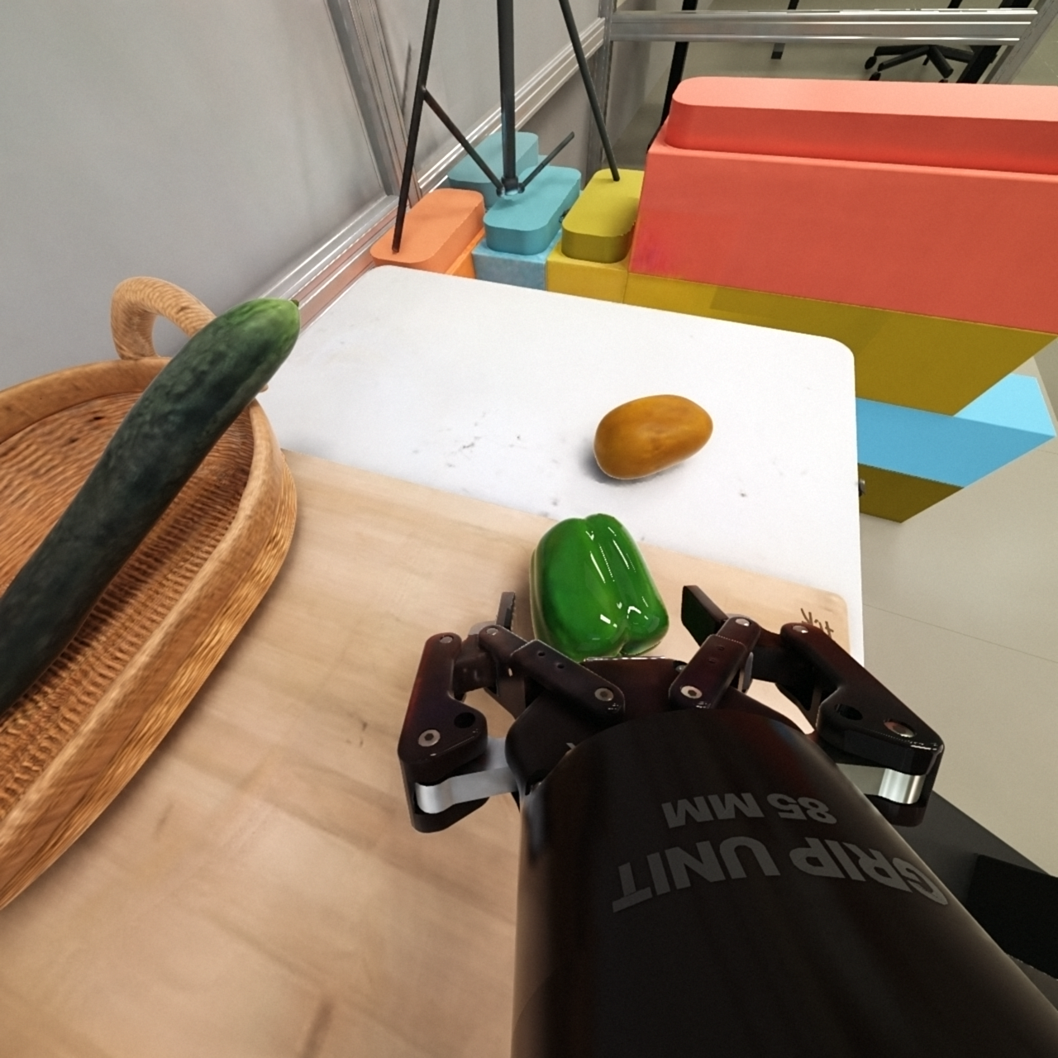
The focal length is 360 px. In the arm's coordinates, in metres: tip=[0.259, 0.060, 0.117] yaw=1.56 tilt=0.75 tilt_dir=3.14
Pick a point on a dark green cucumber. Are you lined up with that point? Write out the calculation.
Dark green cucumber: at (160, 427)
Where the gripper would land if lowered vertically: (588, 611)
Offset right in the picture ≈ -0.241 m
Offset up in the picture ≈ 0.086 m
Picture right, in the arm's axes = (cos(yaw), sin(yaw)) = (cos(1.56), sin(1.56)) = (0.011, 1.000)
Picture up, in the arm's axes = (-sin(yaw), cos(yaw)) = (-1.000, 0.011)
Move = offset right × picture right + offset up × picture up = -0.241 × (0.011, 1.000) + 0.086 × (-1.000, 0.011) = (-0.089, -0.240) m
New position = tip + move = (0.259, 0.060) + (-0.089, -0.240) = (0.170, -0.180) m
Length of the move = √((-0.089)² + (-0.240)²) = 0.256 m
Lined up (within 0.02 m)? 0.256 ≥ 0.02, so no
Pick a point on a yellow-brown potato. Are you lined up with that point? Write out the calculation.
Yellow-brown potato: at (635, 444)
Where the gripper would land if lowered vertically: (588, 611)
Offset right in the picture ≈ 0.045 m
Offset up in the picture ≈ 0.120 m
Picture right, in the arm's axes = (cos(yaw), sin(yaw)) = (cos(1.56), sin(1.56)) = (0.011, 1.000)
Picture up, in the arm's axes = (-sin(yaw), cos(yaw)) = (-1.000, 0.011)
Move = offset right × picture right + offset up × picture up = 0.045 × (0.011, 1.000) + 0.120 × (-1.000, 0.011) = (-0.120, 0.046) m
New position = tip + move = (0.259, 0.060) + (-0.120, 0.046) = (0.139, 0.106) m
Length of the move = √((-0.120)² + 0.046²) = 0.129 m
Lined up (within 0.02 m)? 0.129 ≥ 0.02, so no
